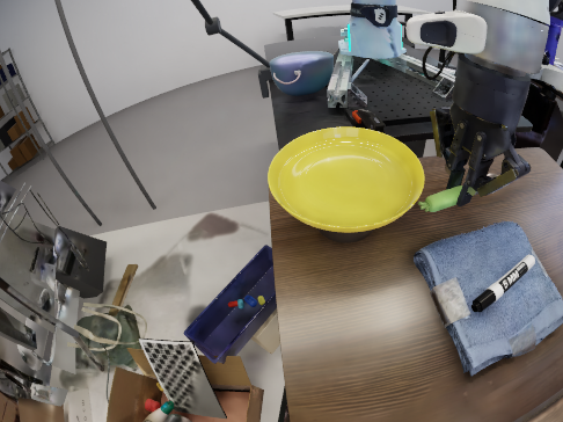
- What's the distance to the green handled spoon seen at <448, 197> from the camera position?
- 27.5 cm
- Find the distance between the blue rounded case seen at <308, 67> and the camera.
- 53.0 cm
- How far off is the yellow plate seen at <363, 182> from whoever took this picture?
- 30.5 cm
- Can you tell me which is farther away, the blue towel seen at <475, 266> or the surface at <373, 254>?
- the surface at <373, 254>
